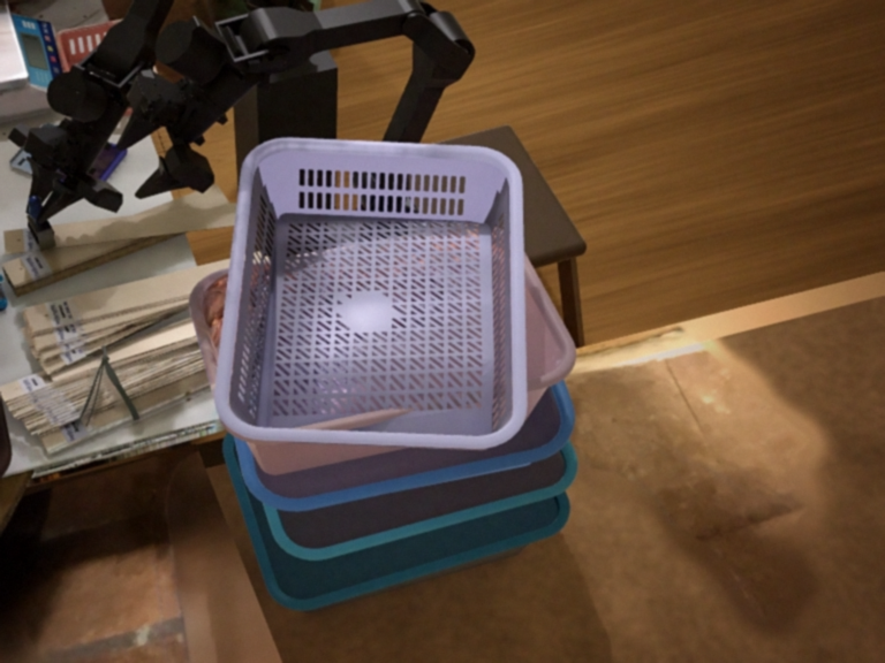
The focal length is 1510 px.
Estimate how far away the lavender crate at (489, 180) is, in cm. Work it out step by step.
Actual size ≈ 34.5 cm
Opposite edges: (227, 287), (525, 300)
Size in pixels = √((525 − 227)² + (300 − 287)²) = 298 px
Distance = focal length × actual size ÷ size in pixels = 1510 × 34.5 ÷ 298 = 174.8 cm
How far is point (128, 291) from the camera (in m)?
2.111
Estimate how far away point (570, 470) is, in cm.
200.5
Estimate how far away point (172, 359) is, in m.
2.056
